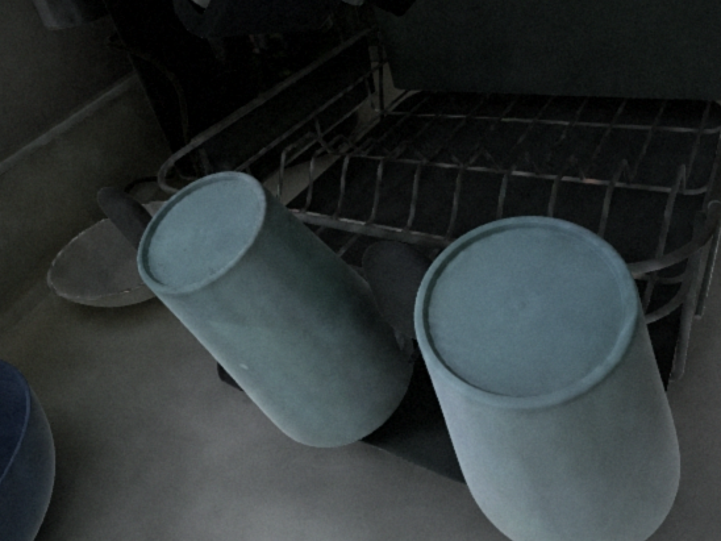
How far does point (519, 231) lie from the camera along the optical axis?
150mm

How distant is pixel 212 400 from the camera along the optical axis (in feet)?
1.146

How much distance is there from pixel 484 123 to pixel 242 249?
401mm

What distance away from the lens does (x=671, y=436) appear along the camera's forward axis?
0.181 meters

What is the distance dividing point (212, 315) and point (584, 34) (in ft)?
1.275

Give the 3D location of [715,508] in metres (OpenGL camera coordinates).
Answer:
(0.157, -0.105, -0.239)

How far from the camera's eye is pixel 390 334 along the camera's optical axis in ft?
0.853

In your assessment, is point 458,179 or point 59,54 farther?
point 59,54

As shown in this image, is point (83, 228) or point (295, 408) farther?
point (83, 228)

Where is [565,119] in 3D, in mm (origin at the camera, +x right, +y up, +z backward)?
(190, 141, -499)

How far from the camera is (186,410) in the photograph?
0.348m

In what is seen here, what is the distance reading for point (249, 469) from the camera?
0.998 ft

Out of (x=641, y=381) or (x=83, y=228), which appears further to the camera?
(x=83, y=228)

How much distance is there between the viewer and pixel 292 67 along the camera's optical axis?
1.749ft

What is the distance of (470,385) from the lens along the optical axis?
0.424 feet

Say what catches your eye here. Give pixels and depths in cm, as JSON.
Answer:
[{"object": "light blue cup", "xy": [549, 295], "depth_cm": 13.6}, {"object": "dish rack", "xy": [386, 265], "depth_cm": 20.9}]

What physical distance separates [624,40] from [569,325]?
378mm

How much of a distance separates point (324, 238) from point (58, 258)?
0.763 ft
